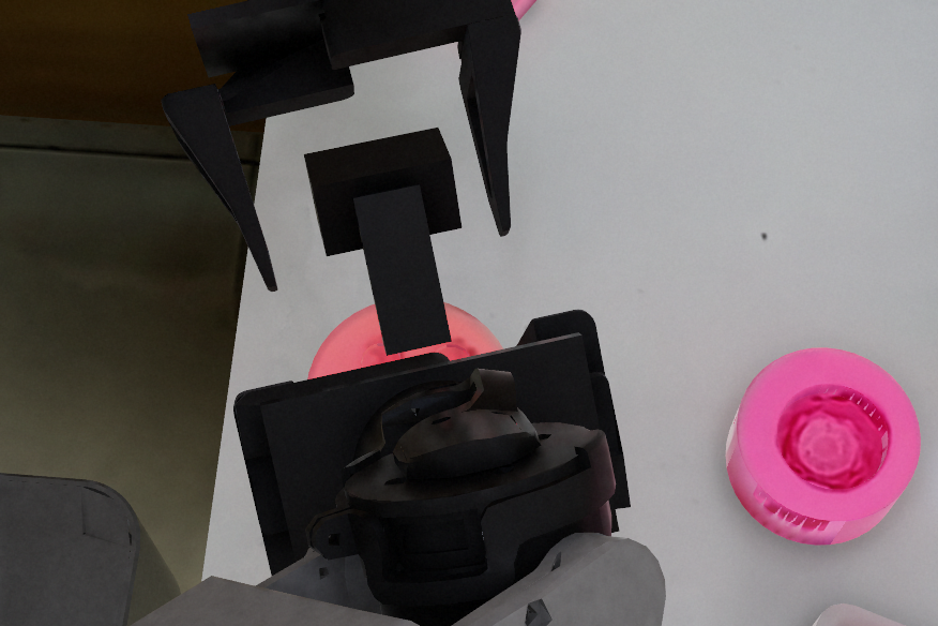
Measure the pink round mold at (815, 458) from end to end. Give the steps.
Real span ≈ 8.1 cm
Endpoints: (778, 534), (866, 359)
Span in pixels = √((866 − 778)² + (534 − 359)²) = 196 px
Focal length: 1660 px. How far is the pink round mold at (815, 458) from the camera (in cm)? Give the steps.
Depth = focal length × real span ÷ span in pixels = 1660 × 8.1 ÷ 196 = 68.6 cm
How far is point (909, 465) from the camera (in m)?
0.673
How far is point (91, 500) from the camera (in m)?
1.218
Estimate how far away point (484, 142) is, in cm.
63.4
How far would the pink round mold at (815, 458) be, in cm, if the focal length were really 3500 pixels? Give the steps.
Depth = focal length × real span ÷ span in pixels = 3500 × 8.1 ÷ 196 = 144.6 cm
